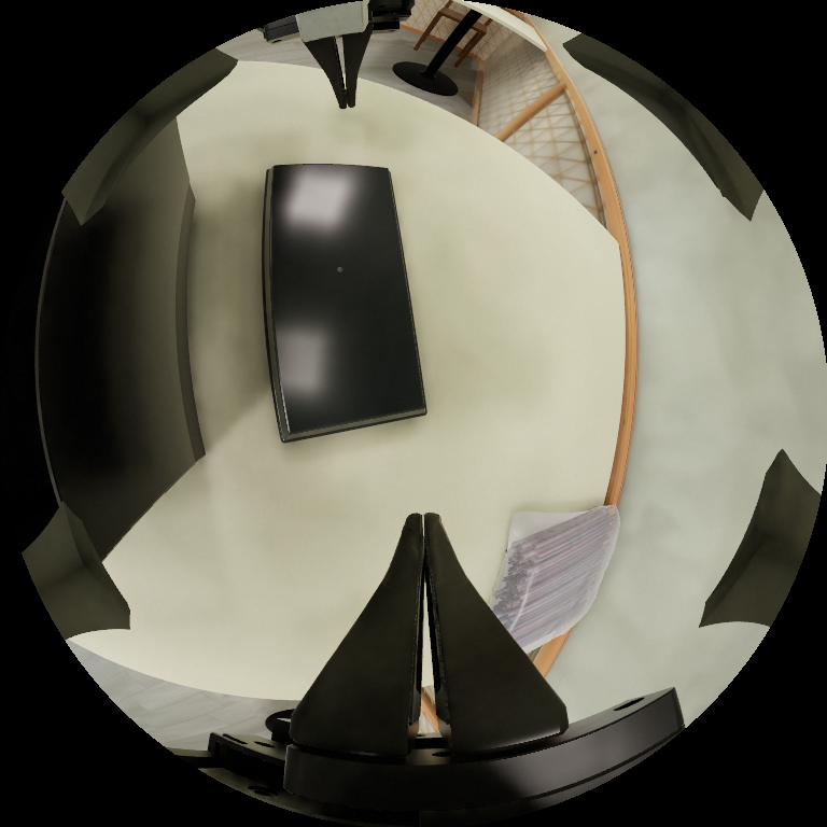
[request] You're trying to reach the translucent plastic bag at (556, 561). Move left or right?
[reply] right
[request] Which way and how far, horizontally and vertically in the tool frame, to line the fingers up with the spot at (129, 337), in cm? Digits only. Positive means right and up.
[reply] (-12.8, 7.2)
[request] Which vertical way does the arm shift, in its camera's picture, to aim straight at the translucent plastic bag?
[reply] down
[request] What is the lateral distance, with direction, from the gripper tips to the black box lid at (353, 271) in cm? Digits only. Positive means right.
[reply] -4.6
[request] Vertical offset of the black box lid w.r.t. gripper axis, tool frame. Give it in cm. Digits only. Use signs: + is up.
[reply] 7.4
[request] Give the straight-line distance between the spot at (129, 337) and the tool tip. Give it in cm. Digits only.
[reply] 14.8
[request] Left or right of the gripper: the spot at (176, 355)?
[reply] left
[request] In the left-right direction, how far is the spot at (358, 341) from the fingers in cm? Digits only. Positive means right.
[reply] -4.1
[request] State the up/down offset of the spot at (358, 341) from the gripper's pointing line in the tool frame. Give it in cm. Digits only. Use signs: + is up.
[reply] 2.7
